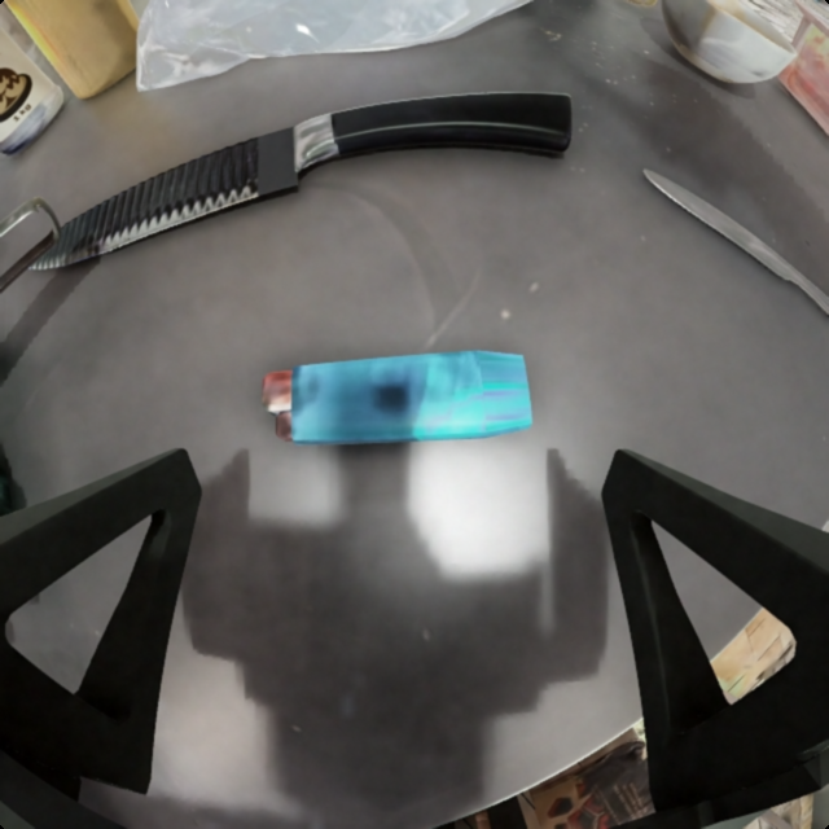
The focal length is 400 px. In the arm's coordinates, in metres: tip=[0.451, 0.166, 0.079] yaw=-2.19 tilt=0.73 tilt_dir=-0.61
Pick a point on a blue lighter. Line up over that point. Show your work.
Blue lighter: at (374, 391)
Where the gripper would land: (403, 478)
Offset right in the image ≈ -0.008 m
Offset up in the image ≈ 0.026 m
Image right, in the arm's axes = (cos(yaw), sin(yaw)) = (cos(-2.19), sin(-2.19)) = (-0.580, -0.814)
Image up, in the arm's axes = (-sin(yaw), cos(yaw)) = (0.814, -0.580)
Move = offset right · image right + offset up · image up = -0.008 · (-0.580, -0.814) + 0.026 · (0.814, -0.580) = (0.026, -0.009) m
Goal = tip + move = (0.451, 0.166) + (0.026, -0.009) = (0.477, 0.157) m
Length of the move = √(0.026² + (-0.009)²) = 0.028 m
Lined up to begin with (within 0.02 m)? 0.028 ≥ 0.02, so no
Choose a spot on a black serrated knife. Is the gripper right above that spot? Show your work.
Black serrated knife: at (92, 235)
Where the gripper would land: (403, 478)
Offset right in the image ≈ -0.161 m
Offset up in the image ≈ 0.115 m
Image right, in the arm's axes = (cos(yaw), sin(yaw)) = (cos(-2.19), sin(-2.19)) = (-0.580, -0.814)
Image up, in the arm's axes = (-sin(yaw), cos(yaw)) = (0.814, -0.580)
Move = offset right · image right + offset up · image up = -0.161 · (-0.580, -0.814) + 0.115 · (0.814, -0.580) = (0.187, 0.064) m
Goal = tip + move = (0.451, 0.166) + (0.187, 0.064) = (0.638, 0.230) m
Length of the move = √(0.187² + 0.064²) = 0.198 m
Lined up (within 0.02 m)? 0.198 ≥ 0.02, so no
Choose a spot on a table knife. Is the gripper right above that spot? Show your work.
Table knife: at (748, 240)
Where the gripper would land: (403, 478)
Offset right in the image ≈ 0.177 m
Offset up in the image ≈ 0.112 m
Image right, in the arm's axes = (cos(yaw), sin(yaw)) = (cos(-2.19), sin(-2.19)) = (-0.580, -0.814)
Image up, in the arm's axes = (-sin(yaw), cos(yaw)) = (0.814, -0.580)
Move = offset right · image right + offset up · image up = 0.177 · (-0.580, -0.814) + 0.112 · (0.814, -0.580) = (-0.011, -0.209) m
Goal = tip + move = (0.451, 0.166) + (-0.011, -0.209) = (0.440, -0.043) m
Length of the move = √((-0.011)² + (-0.209)²) = 0.209 m
Lined up (within 0.02 m)? 0.209 ≥ 0.02, so no
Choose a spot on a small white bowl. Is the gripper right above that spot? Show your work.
Small white bowl: at (692, 55)
Where the gripper would land: (403, 478)
Offset right in the image ≈ 0.221 m
Offset up in the image ≈ 0.303 m
Image right, in the arm's axes = (cos(yaw), sin(yaw)) = (cos(-2.19), sin(-2.19)) = (-0.580, -0.814)
Image up, in the arm's axes = (-sin(yaw), cos(yaw)) = (0.814, -0.580)
Move = offset right · image right + offset up · image up = 0.221 · (-0.580, -0.814) + 0.303 · (0.814, -0.580) = (0.118, -0.356) m
Goal = tip + move = (0.451, 0.166) + (0.118, -0.356) = (0.569, -0.190) m
Length of the move = √(0.118² + (-0.356)²) = 0.375 m
Lined up (within 0.02 m)? 0.375 ≥ 0.02, so no
